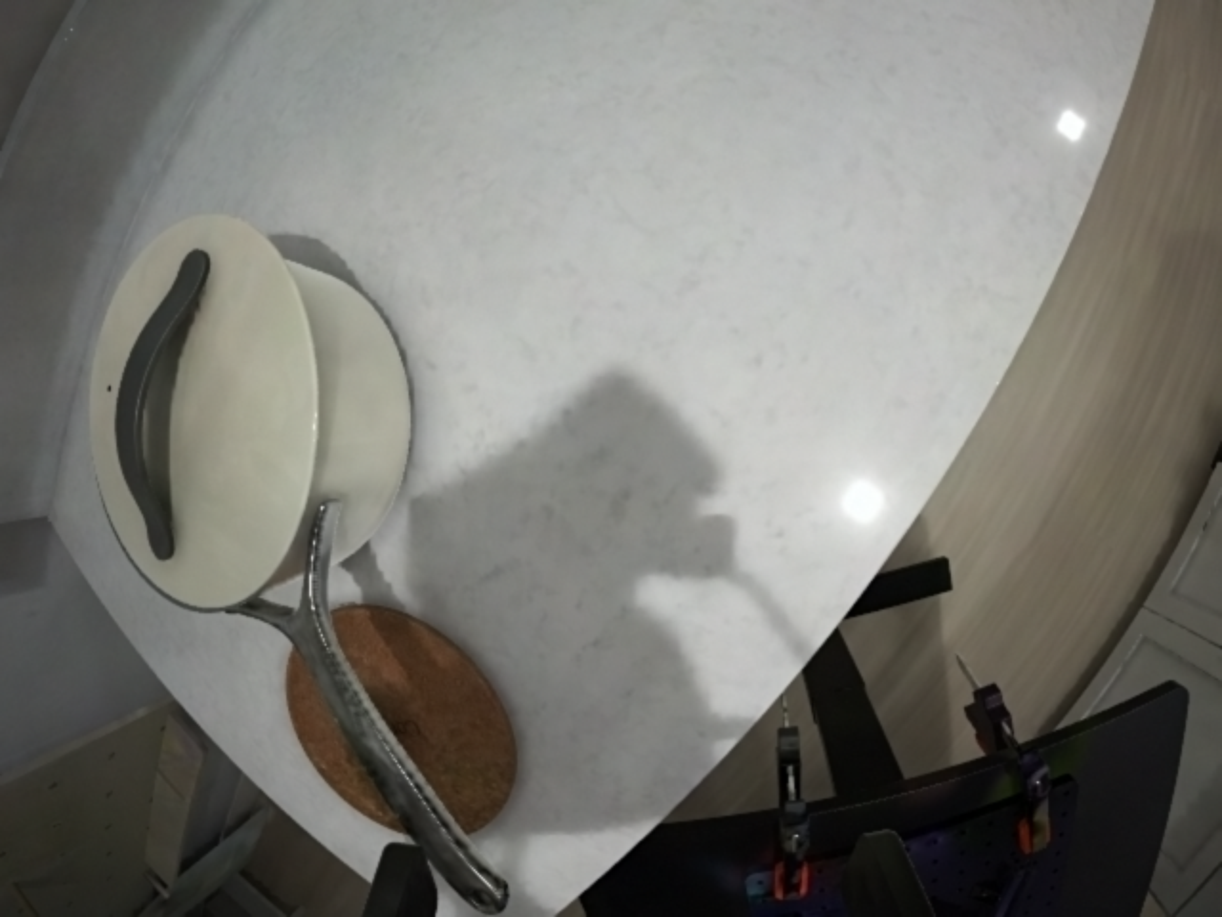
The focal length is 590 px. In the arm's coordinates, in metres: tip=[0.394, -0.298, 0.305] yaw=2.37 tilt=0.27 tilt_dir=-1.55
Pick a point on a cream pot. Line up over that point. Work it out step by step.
Cream pot: at (359, 501)
Where the gripper would land: (698, 580)
Gap right in the picture ≈ -0.168 m
Gap up in the picture ≈ 0.046 m
Picture right, in the arm's axes = (cos(yaw), sin(yaw)) = (cos(2.37), sin(2.37)) = (-0.717, 0.697)
Picture up, in the arm's axes = (-sin(yaw), cos(yaw)) = (-0.697, -0.717)
Move = gap right × picture right + gap up × picture up = -0.168 × (-0.717, 0.697) + 0.046 × (-0.697, -0.717) = (0.088, -0.150) m
Target = tip + move = (0.394, -0.298) + (0.088, -0.150) = (0.482, -0.448) m
Length of the move = √(0.088² + (-0.150)²) = 0.174 m
Lined up before the move (within 0.02 m)? 0.174 ≥ 0.02, so no
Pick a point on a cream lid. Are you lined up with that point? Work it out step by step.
Cream lid: at (195, 493)
Where the gripper would land: (698, 580)
Gap right in the picture ≈ -0.233 m
Gap up in the picture ≈ 0.054 m
Picture right, in the arm's axes = (cos(yaw), sin(yaw)) = (cos(2.37), sin(2.37)) = (-0.717, 0.697)
Picture up, in the arm's axes = (-sin(yaw), cos(yaw)) = (-0.697, -0.717)
Move = gap right × picture right + gap up × picture up = -0.233 × (-0.717, 0.697) + 0.054 × (-0.697, -0.717) = (0.129, -0.201) m
Target = tip + move = (0.394, -0.298) + (0.129, -0.201) = (0.523, -0.499) m
Length of the move = √(0.129² + (-0.201)²) = 0.239 m
Lined up (within 0.02 m)? 0.239 ≥ 0.02, so no
